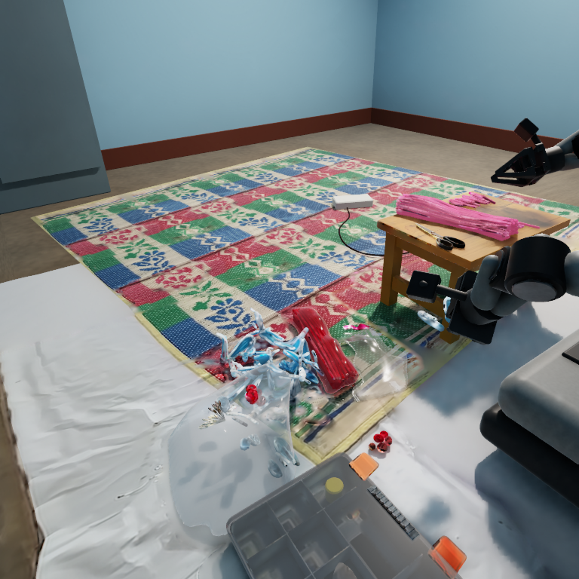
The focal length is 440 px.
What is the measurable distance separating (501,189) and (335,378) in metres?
1.626

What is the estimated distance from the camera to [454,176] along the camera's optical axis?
2.323m

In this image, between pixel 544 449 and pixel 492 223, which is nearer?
pixel 544 449

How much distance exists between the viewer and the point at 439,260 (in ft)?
3.505

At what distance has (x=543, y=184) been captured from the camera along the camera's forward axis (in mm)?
2173

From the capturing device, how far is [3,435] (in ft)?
3.005

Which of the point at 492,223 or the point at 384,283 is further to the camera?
the point at 384,283

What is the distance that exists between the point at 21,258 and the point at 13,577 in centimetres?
126.0

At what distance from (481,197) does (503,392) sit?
2.339ft

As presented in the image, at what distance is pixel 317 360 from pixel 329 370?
0.117 feet

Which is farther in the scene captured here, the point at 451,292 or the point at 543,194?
the point at 543,194

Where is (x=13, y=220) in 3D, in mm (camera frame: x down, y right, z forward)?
(-312, -1248, 1981)

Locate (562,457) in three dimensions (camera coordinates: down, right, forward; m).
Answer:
(0.269, 0.437, 0.702)

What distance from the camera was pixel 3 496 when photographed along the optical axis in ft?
2.606

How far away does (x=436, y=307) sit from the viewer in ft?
3.695

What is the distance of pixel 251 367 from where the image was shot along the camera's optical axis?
1.006 m

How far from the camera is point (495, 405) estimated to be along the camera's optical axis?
80.8 cm
